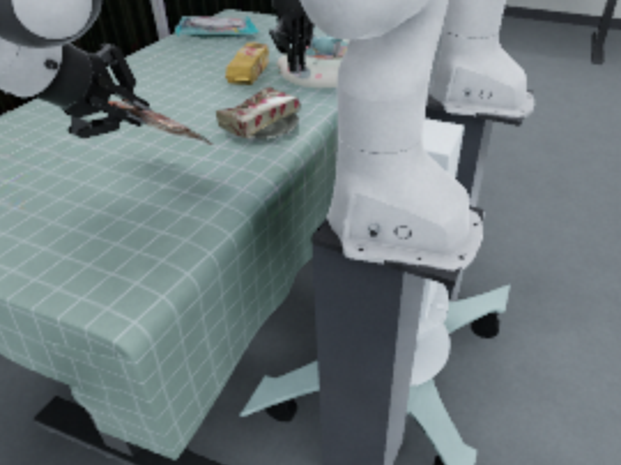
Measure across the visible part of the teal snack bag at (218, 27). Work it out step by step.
Physical size ≈ 20.7 cm
Edges: (177, 27), (254, 27)
Apparent size = 254 - 177 = 77 px
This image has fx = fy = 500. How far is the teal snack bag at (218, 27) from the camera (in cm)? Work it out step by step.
Depth = focal length * physical size / apparent size = 500 * 20.7 / 77 = 134.4 cm
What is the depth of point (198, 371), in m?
0.716
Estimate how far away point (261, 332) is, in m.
1.431
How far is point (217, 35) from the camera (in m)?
1.344
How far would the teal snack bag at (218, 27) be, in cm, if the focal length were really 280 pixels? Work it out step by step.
Depth = focal length * physical size / apparent size = 280 * 20.7 / 77 = 75.3 cm
